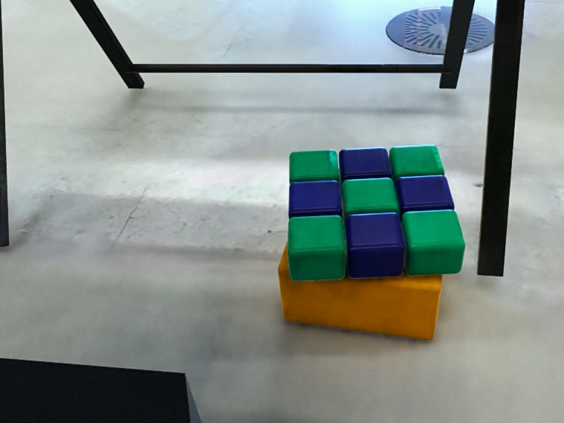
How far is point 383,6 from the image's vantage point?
1.426 m

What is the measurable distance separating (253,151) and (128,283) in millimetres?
322

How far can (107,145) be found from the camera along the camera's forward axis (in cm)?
105.2

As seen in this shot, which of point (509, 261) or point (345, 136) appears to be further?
point (345, 136)

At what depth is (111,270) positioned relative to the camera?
81.6 centimetres

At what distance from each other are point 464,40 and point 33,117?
77.1cm

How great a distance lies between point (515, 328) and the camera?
2.248ft

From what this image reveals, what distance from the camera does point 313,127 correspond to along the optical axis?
1.047 m

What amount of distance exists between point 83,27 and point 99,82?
291 mm

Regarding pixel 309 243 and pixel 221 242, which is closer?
pixel 309 243

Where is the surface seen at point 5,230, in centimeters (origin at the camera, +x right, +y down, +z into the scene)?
(-37.7, 2.7, 85.6)

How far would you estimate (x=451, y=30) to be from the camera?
94.4cm

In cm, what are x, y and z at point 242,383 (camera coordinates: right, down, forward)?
(-4.3, 18.7, 66.2)

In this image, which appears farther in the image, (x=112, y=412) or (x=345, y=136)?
(x=345, y=136)

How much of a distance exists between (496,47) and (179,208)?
1.593ft

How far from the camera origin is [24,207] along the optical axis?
0.938 meters

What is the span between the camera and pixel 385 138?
1005 mm
